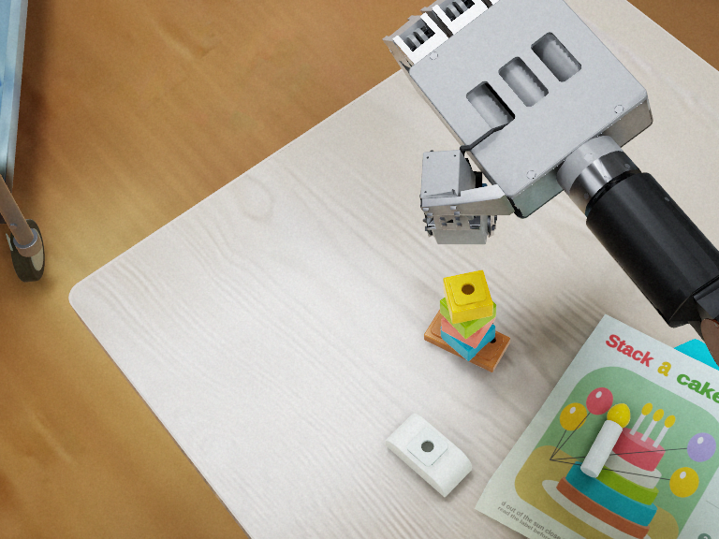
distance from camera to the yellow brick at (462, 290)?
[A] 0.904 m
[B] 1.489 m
[A]

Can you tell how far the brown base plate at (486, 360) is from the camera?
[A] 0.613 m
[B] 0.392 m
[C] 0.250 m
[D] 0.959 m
[D]

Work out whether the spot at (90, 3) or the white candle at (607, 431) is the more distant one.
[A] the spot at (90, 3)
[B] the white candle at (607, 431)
[A]

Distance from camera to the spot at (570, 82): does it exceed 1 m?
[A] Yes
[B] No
[B]

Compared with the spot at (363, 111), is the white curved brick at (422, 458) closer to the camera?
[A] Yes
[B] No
[A]

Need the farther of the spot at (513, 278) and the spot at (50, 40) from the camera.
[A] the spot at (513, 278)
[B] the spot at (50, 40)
[B]

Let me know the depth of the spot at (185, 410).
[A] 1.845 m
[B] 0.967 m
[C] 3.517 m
[B]

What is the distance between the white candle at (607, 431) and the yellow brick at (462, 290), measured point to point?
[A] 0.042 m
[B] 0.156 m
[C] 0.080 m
[B]

